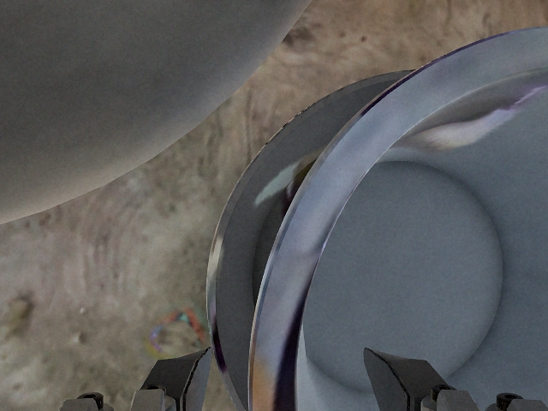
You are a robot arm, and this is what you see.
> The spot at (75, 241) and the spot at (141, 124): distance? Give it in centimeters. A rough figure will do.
20 centimeters
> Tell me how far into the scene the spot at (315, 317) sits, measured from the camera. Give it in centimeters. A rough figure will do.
32 centimeters
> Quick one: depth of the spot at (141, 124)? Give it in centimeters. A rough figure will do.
12 centimeters
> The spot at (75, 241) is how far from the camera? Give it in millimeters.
296 millimeters
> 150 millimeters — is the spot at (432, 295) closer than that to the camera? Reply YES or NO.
NO
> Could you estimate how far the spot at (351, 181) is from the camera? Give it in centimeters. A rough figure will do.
17 centimeters
